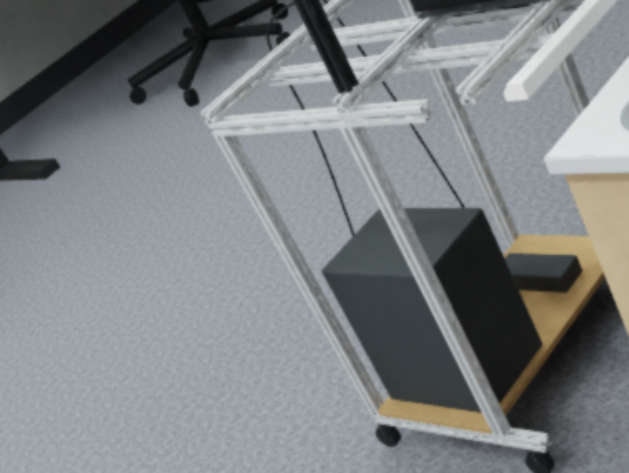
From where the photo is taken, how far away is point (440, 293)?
61.02 inches

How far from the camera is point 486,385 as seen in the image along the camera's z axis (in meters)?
1.617

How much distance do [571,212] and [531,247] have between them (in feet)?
0.822

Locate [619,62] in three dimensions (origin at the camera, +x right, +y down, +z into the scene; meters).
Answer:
(0.710, -0.404, 2.680)

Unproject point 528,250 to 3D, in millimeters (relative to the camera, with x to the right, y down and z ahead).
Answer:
(374, 24, 2010)

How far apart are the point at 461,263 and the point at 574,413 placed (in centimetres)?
31.9

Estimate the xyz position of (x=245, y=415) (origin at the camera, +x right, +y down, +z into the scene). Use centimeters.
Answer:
(-12.7, 33.1, 215.0)

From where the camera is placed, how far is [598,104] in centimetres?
109.6

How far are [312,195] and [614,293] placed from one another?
5.718 feet

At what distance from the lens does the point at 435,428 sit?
1.758 m

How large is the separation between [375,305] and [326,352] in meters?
0.540

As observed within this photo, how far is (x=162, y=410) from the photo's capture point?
230.2 centimetres

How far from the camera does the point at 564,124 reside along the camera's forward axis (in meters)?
2.546

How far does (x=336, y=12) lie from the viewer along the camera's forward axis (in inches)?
68.83

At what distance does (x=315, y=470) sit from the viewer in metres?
1.914

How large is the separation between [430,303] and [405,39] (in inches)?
13.79

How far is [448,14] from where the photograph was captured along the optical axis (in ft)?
4.857
